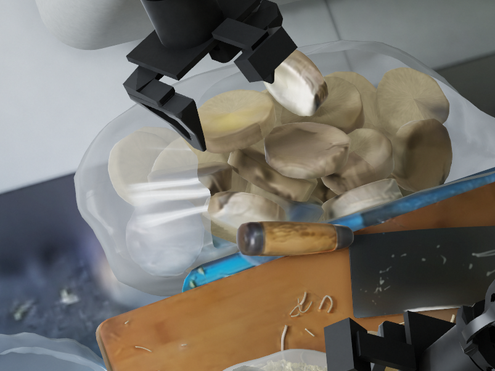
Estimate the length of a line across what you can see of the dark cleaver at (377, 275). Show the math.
True size ≈ 7.8 cm
Endpoints: (377, 316), (378, 232)
Apparent size = sqrt((378 - 377)^2 + (316 - 232)^2) = 84 px
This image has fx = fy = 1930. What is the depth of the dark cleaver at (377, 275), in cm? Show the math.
Distance from the camera = focal length * true size / apparent size = 1930 * 7.8 / 84 = 179.2 cm
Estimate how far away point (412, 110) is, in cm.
200.4
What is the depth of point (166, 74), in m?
1.579
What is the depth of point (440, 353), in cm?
138.8
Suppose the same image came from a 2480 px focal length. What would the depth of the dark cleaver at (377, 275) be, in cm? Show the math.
Distance from the camera = focal length * true size / apparent size = 2480 * 7.8 / 84 = 230.3 cm
